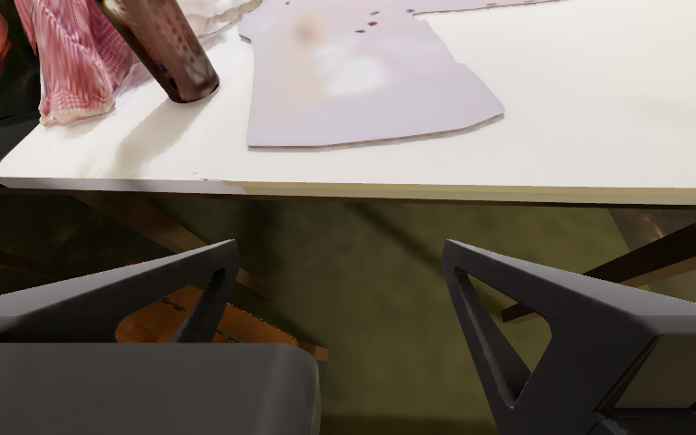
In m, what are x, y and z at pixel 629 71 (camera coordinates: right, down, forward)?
(0.296, -0.154, 0.256)

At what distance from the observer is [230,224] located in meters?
1.195

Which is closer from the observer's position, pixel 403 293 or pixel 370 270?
pixel 403 293

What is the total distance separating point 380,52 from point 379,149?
0.579 ft

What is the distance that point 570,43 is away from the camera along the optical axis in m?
0.294

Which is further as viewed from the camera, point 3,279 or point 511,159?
point 3,279

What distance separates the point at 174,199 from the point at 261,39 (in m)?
1.250

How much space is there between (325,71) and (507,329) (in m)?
0.963

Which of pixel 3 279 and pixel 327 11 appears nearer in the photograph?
pixel 327 11

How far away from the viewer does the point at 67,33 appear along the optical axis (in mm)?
283

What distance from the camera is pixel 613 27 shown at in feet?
0.985

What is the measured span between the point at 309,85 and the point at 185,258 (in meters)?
0.283

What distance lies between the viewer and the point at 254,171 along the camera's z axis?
0.793ft

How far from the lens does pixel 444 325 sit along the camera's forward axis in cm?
86.0

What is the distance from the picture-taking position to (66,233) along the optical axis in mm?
1286

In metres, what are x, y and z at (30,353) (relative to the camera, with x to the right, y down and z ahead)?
(-0.047, 0.020, 0.036)

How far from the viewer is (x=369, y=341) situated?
861mm
